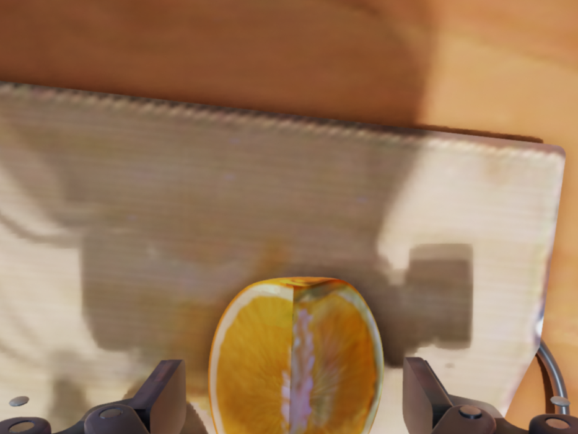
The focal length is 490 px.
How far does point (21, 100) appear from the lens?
186mm

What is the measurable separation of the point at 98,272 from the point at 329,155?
0.325ft

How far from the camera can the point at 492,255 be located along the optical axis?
185mm

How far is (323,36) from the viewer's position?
19.5 cm

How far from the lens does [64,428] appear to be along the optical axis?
197mm

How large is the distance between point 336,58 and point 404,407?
13.2cm

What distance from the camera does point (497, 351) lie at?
0.188 metres

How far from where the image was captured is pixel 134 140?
0.609ft

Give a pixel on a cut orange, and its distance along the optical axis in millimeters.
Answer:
(280, 376), 153 millimeters

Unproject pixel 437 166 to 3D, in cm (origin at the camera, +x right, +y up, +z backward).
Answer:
(5.6, 1.9, -18.2)

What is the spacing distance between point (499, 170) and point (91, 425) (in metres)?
0.156

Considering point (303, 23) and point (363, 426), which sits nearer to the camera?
point (363, 426)

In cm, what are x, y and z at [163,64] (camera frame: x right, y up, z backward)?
(-5.0, 6.1, -19.9)

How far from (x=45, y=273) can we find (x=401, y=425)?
15.0 centimetres

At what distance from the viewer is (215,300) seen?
19.0 cm

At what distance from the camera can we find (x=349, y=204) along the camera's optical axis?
7.28 inches

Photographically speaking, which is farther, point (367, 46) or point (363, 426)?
point (367, 46)
